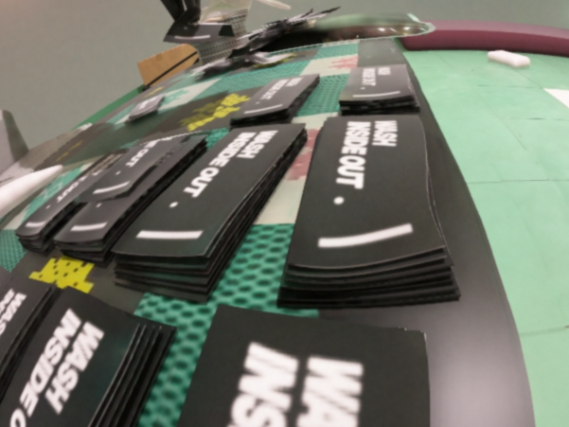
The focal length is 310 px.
Q1. Please tell me whether the surface at 232,91 or the surface at 345,247 is farther from the camera.
A1. My answer is the surface at 232,91.

Q2. Say whether the surface at 345,31 is located less than 20 cm from the camera that shot this.
A2. no

Q3. I need the actual distance from the surface at 564,105 to the surface at 350,216, not the on-screen one.
A3. Roughly 106.7 cm in a straight line.

Q4. What is the Euclidean distance between the surface at 345,31 and the surface at 555,177?
A4. 46.7 cm

Q5. Please determine whether the surface at 555,177 is closer to the camera than the surface at 350,216.
A5. no

